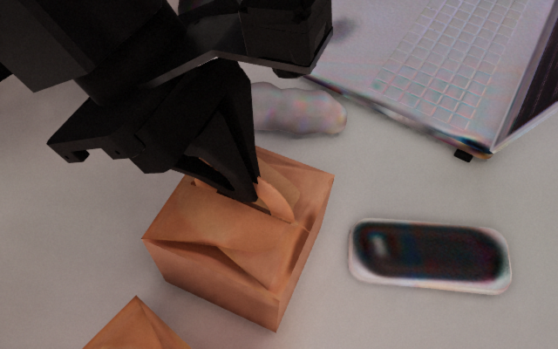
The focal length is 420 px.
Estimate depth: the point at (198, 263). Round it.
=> 10 in.
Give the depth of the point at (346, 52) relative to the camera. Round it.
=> 18 in.
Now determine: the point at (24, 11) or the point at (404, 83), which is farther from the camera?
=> The point at (404, 83).
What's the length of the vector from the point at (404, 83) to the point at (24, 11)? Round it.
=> 15 in.
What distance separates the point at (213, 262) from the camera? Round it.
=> 10 in.
